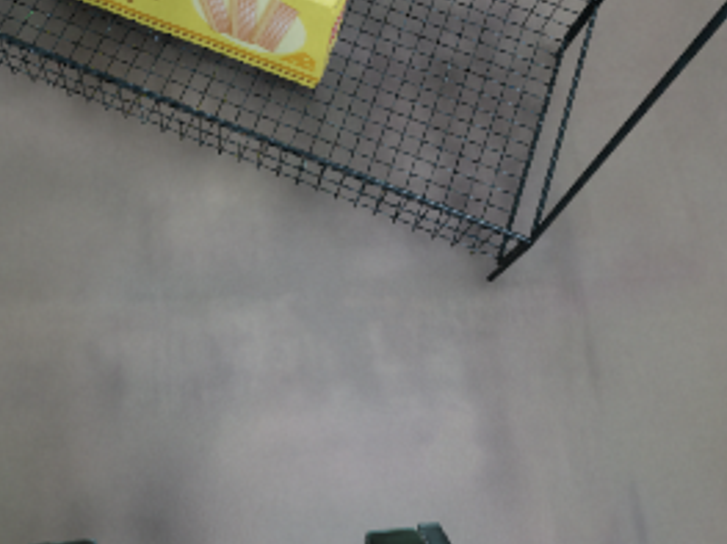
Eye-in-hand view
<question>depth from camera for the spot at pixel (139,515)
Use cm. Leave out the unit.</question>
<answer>39.2</answer>
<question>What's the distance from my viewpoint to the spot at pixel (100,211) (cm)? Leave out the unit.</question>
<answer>43.5</answer>
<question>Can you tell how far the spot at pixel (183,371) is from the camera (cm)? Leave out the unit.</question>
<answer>41.8</answer>
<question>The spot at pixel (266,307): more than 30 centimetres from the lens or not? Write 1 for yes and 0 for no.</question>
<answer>1</answer>
